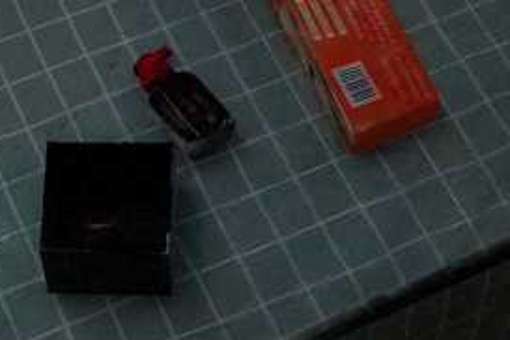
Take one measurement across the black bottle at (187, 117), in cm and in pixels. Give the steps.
True size ≈ 5.3 cm
Opposite edges: (168, 135), (213, 95)
Apparent size = sqrt((213 - 168)^2 + (135 - 95)^2) = 60 px
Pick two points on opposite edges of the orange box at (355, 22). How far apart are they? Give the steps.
True size ≈ 9.5 cm
Opposite edges: (297, 53), (390, 5)
Apparent size = sqrt((390 - 297)^2 + (53 - 5)^2) = 105 px
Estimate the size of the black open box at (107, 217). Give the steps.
True size ≈ 12.6 cm
Opposite edges: (106, 295), (109, 142)
Apparent size = sqrt((109 - 106)^2 + (295 - 142)^2) = 153 px
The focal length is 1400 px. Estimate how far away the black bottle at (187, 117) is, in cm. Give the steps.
Depth = focal length * true size / apparent size = 1400 * 5.3 / 60 = 123.7 cm
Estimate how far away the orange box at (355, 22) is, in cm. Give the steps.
Depth = focal length * true size / apparent size = 1400 * 9.5 / 105 = 126.7 cm
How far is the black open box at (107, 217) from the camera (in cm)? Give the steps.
Depth = focal length * true size / apparent size = 1400 * 12.6 / 153 = 115.3 cm
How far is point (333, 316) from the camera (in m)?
1.157
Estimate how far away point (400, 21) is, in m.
1.316
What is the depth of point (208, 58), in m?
1.291
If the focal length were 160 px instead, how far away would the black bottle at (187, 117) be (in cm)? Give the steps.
Depth = focal length * true size / apparent size = 160 * 5.3 / 60 = 14.1 cm
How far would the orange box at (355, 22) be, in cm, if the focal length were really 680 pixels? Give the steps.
Depth = focal length * true size / apparent size = 680 * 9.5 / 105 = 61.5 cm
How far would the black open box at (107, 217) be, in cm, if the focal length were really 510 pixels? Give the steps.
Depth = focal length * true size / apparent size = 510 * 12.6 / 153 = 42.0 cm
